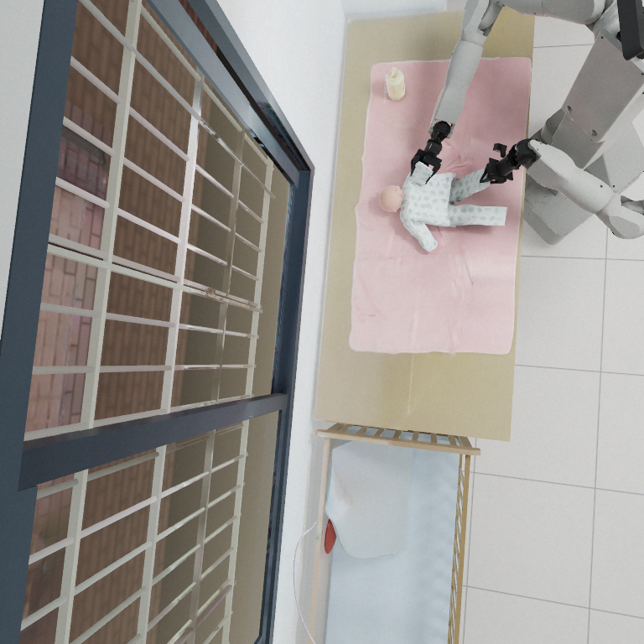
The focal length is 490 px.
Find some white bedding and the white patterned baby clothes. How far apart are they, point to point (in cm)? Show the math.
White bedding: pixel (364, 488), depth ≈ 219.6 cm
White patterned baby clothes: pixel (438, 188), depth ≈ 200.5 cm
Offset across the image ≈ 132.8 cm
Depth offset = 219.6 - 200.5 = 19.1 cm
Straight-line distance = sqrt(offset across the image^2 + depth offset^2) = sqrt(132.8^2 + 19.1^2) = 134.2 cm
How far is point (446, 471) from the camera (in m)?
2.29
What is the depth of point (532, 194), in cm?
246.9
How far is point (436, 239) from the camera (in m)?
2.06
